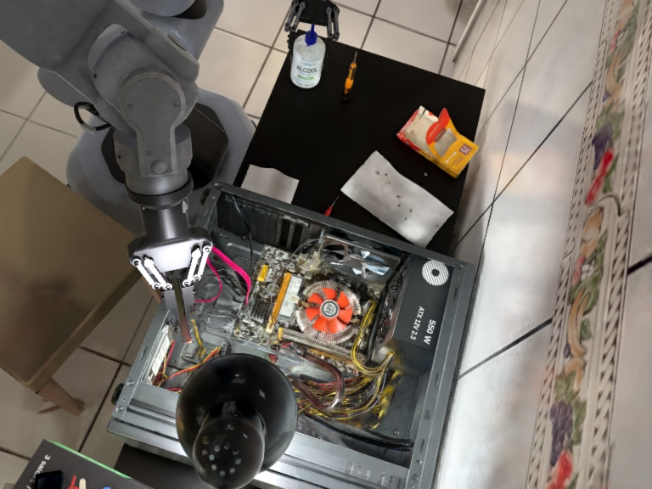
The scene depth at the cotton swab box at (423, 134) is 1205 mm.
The white alcohol bottle at (303, 54) and the cotton swab box at (423, 134) sit about 284 mm from each other.
From where the picture was taken, the white alcohol bottle at (303, 54) is about 1126 mm away.
The estimated distance from pixel (236, 95) to the black desk lamp at (260, 415) is 1729 mm.
From the look of it, pixel (239, 59) is 2174 mm from the camera.
Between the black desk lamp at (260, 415) and the white paper towel at (407, 212), the more distant from the lens is the white paper towel.
The distance between the camera and pixel (233, 86) comes out to 2125 mm.
